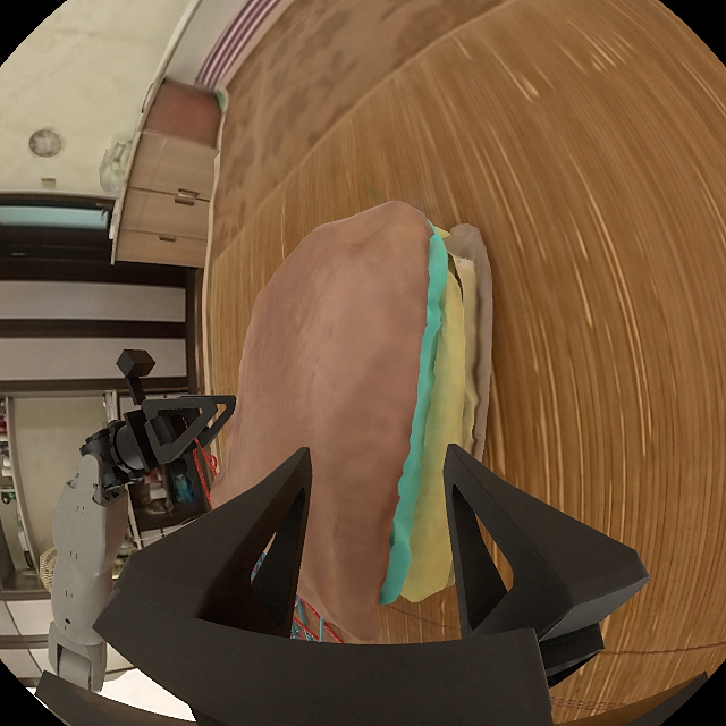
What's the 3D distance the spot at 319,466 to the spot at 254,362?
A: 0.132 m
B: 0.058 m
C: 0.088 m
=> A
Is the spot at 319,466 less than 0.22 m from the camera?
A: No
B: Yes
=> B
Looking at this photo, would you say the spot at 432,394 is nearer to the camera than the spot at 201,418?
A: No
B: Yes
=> B
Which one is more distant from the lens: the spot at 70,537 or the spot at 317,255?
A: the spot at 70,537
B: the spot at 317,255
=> A
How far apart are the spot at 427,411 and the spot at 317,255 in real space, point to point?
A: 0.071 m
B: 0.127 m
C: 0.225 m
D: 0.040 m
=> B
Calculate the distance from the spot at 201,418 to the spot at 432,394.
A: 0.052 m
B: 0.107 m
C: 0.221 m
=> C
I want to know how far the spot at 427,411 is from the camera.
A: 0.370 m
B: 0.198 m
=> B
